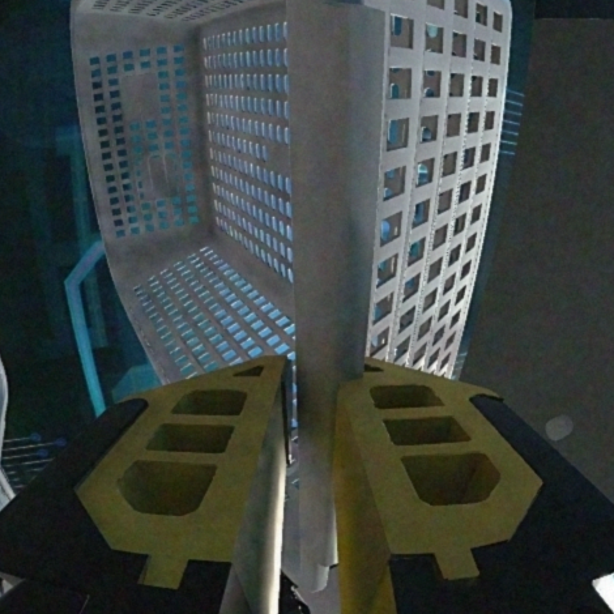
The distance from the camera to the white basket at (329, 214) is 2 inches.
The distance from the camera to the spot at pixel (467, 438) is 2 inches.
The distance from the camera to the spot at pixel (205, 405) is 3 inches.
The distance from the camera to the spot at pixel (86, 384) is 22 inches.
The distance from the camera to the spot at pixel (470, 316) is 33 inches.
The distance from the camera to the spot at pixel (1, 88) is 14 inches.
